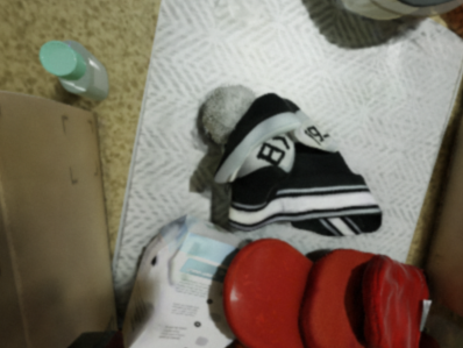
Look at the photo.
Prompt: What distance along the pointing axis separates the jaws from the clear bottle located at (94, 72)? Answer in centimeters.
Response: About 22.6 cm

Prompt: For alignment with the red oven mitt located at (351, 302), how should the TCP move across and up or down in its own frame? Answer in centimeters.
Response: 7.1 cm right, 13.0 cm down

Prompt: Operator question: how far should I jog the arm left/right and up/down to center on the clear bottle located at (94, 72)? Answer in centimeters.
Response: 15.8 cm left, 9.7 cm up

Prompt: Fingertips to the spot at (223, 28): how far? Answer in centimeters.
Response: About 36.1 cm

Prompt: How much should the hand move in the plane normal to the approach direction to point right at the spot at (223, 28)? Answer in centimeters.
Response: 6.5 cm left, 15.6 cm up

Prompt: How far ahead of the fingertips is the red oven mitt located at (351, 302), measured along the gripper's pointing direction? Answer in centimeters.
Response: About 27.1 cm

